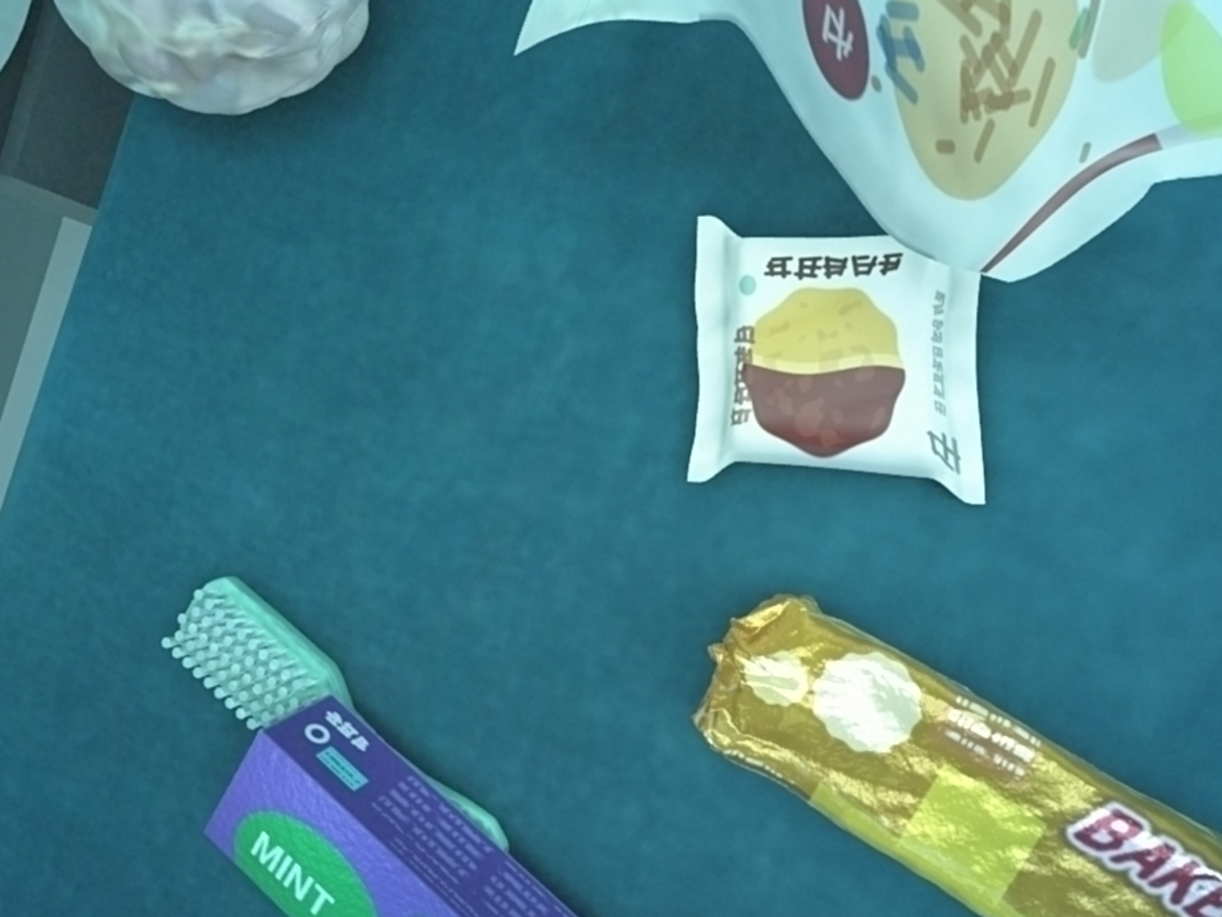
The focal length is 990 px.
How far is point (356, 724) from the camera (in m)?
0.360
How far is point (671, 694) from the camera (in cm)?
35.1
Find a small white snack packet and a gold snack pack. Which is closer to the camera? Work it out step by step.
Small white snack packet: at (837, 308), depth ~ 31.9 cm
Gold snack pack: at (1049, 852), depth ~ 26.7 cm
Compare the depths: 26.7 < 31.9
Closer: gold snack pack
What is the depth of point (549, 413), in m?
0.367
